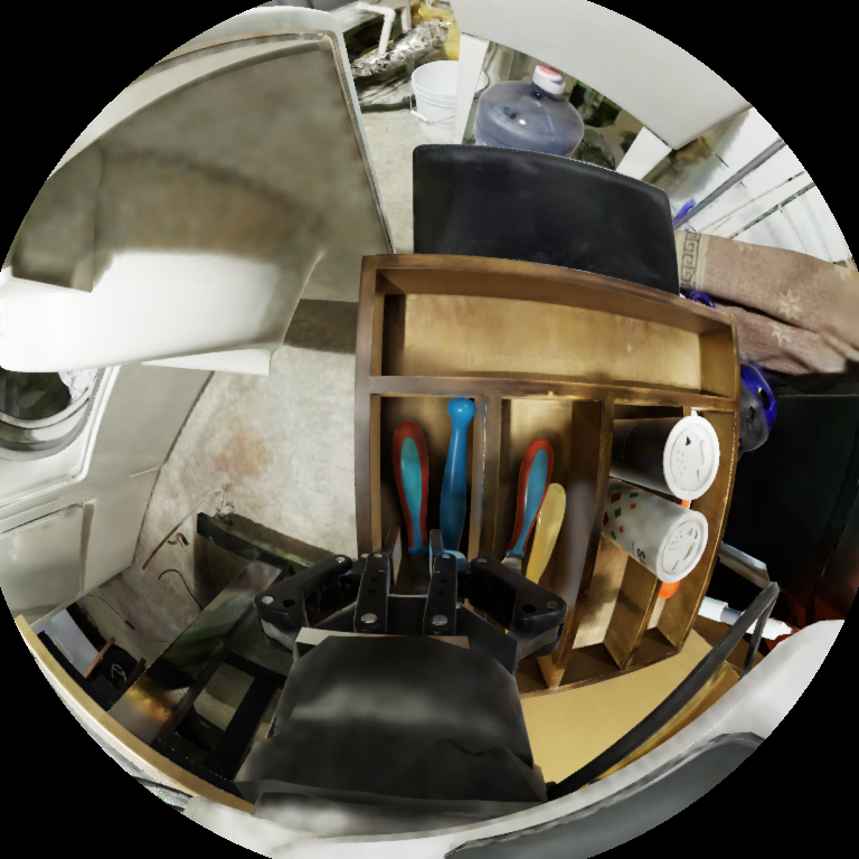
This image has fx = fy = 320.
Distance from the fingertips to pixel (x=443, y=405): 93 millimeters.
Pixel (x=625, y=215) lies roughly 304 millimeters from the fingertips.
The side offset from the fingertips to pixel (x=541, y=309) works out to 87 millimeters right.
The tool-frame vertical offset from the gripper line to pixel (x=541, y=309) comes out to 158 millimeters up.
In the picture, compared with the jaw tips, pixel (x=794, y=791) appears lower.
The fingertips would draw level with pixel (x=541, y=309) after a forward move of 14 millimeters.
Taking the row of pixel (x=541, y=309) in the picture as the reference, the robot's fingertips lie below it.
